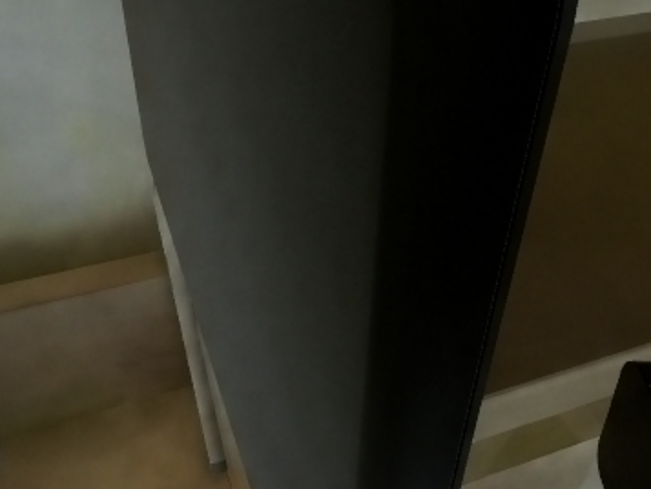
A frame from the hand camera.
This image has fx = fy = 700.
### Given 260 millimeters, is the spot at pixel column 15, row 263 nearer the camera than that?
No.

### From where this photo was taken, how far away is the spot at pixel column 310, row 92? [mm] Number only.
70

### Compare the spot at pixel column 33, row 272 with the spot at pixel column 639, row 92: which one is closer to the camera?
spot at pixel column 639, row 92

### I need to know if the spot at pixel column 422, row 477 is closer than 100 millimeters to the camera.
Yes.

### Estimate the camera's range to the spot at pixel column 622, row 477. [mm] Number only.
93

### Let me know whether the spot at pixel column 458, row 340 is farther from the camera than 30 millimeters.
Yes.

